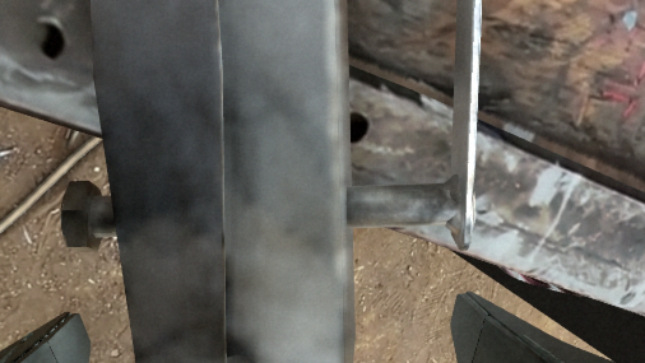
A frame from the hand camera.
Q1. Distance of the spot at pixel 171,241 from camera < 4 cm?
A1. No.

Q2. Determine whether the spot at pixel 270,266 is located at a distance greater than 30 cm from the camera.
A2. No.

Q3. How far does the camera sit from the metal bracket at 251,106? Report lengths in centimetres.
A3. 12.2

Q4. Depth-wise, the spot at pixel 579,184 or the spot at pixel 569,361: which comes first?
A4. spot at pixel 569,361

